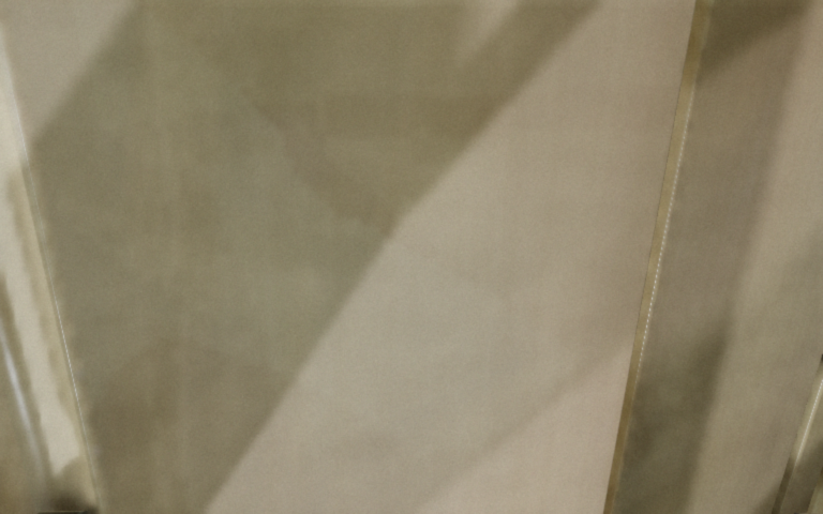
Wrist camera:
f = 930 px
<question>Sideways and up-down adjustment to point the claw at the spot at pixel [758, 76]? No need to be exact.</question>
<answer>3 inches to the right, then 1 inch up</answer>
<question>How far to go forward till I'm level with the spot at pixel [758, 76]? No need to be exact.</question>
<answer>4 inches</answer>
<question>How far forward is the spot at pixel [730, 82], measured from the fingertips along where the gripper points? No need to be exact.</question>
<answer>4 inches</answer>
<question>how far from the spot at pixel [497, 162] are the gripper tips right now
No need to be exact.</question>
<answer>2 inches</answer>
